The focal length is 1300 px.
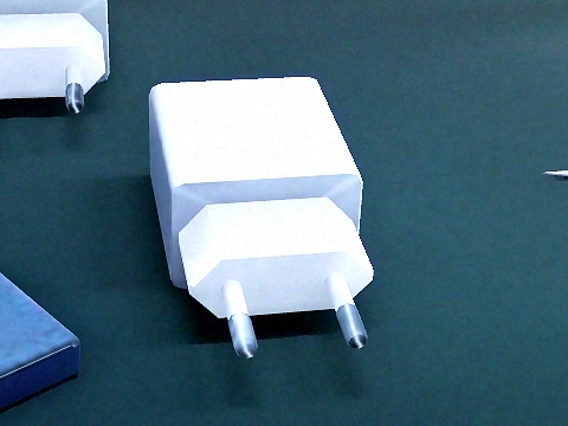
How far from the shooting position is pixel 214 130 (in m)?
0.26

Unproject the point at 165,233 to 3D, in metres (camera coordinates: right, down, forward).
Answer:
(-0.024, 0.004, 0.261)

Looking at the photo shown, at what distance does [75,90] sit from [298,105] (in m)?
0.06

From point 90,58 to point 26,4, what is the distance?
2.4 centimetres

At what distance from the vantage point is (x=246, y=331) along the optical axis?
0.22m

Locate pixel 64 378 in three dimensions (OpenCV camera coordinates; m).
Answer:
(-0.039, 0.029, 0.231)

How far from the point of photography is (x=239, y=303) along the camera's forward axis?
23.0cm

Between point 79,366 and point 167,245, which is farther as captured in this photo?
point 167,245

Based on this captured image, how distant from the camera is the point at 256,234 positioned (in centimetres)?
23.9

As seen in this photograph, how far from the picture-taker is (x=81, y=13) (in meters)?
0.32

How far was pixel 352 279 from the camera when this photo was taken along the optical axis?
0.790ft

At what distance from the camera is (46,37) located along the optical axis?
30.9cm

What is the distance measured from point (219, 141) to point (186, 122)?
0.034 ft

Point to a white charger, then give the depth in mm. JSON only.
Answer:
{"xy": [266, 232], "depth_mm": 240}

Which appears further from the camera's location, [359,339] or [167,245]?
[167,245]

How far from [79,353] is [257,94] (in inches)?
2.89

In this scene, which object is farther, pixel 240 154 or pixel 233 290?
pixel 240 154

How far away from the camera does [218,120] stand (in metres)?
0.27
